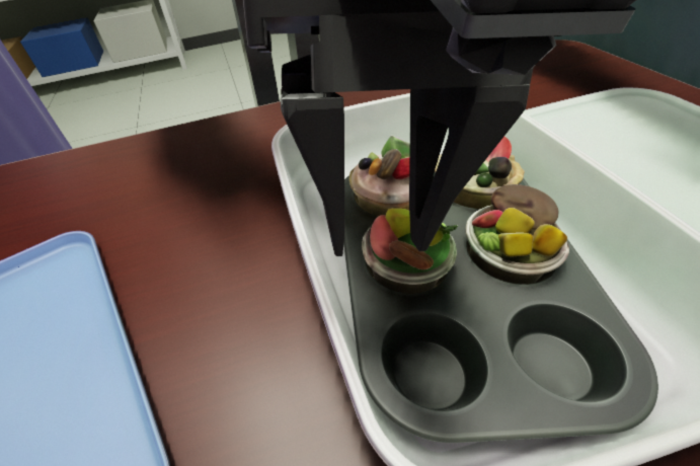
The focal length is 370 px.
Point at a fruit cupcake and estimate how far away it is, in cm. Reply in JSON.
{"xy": [524, 229], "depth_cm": 26.5}
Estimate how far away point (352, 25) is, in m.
0.11
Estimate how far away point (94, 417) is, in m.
0.27
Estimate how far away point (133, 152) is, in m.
0.53
